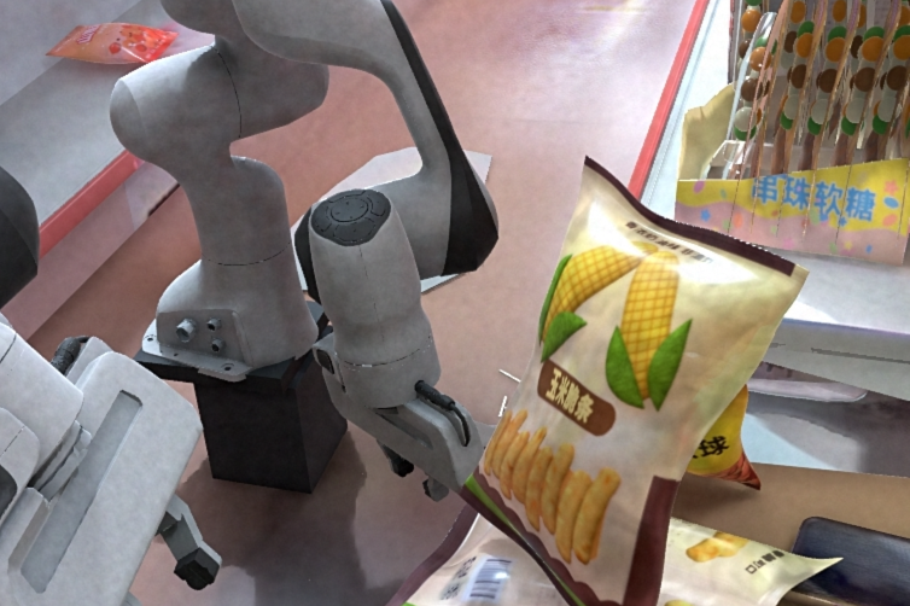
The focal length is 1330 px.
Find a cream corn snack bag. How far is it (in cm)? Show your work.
Pixel: (558, 456)
Opposite edges: (542, 569), (692, 224)
Span in the image = √((692 − 542)² + (569 − 224)²) = 376 px
Physical span ≈ 21.7 cm
Depth = focal length × physical span / span in the image = 1330 × 21.7 / 376 = 76.8 cm
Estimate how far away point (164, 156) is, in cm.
145.5
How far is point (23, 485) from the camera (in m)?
0.602
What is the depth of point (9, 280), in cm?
72.2
